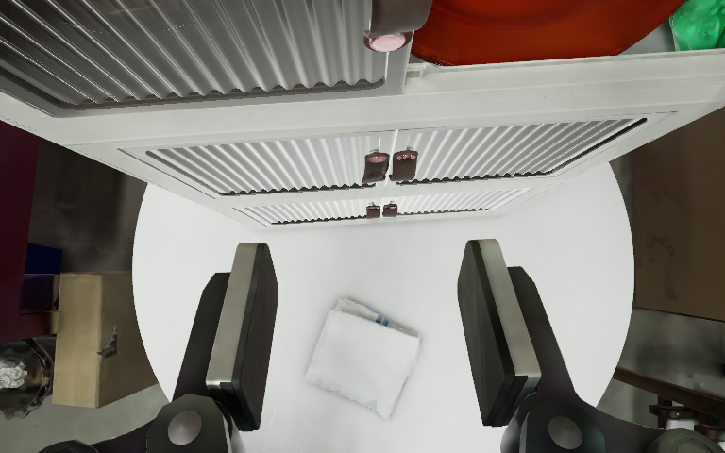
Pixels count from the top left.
Operator: how far is the spot at pixel (708, 440) from the white folded cloth at (379, 371) in real life
Robot: Measured point to point, the white folded cloth at (379, 371) and the spot at pixel (708, 440) are 29.0 inches apart.
Operator: Please report the distance between the lens and the white folded cloth at (379, 371).
Robot: From the lens, the white folded cloth at (379, 371) is about 30.5 inches away.
Operator: Compare the spot at pixel (705, 250) with the spot at pixel (507, 360): which one is closer to the camera?
Robot: In the depth comparison of the spot at pixel (705, 250) and the spot at pixel (507, 360), the closer one is the spot at pixel (507, 360).
Operator: Quick one: depth of the spot at pixel (683, 221)?
Robot: The image puts the spot at pixel (683, 221) at a depth of 50.6 inches.
Operator: Measure how far the spot at pixel (705, 250) and the spot at pixel (479, 234) are from each other.
Robot: The Euclidean distance from the spot at pixel (705, 250) to the spot at pixel (479, 234) measures 31.2 inches.
Operator: dist the spot at pixel (507, 360) to the spot at pixel (683, 221)?
Robot: The distance separating the spot at pixel (507, 360) and the spot at pixel (683, 221) is roughly 59.1 inches.
Operator: What is the depth value of the spot at pixel (686, 70)?
Robot: Along the camera's viewing axis, the spot at pixel (686, 70) is 9.9 inches out.
Operator: The spot at pixel (59, 371) is less than 91 inches from camera, true? Reply YES or NO.
Robot: YES
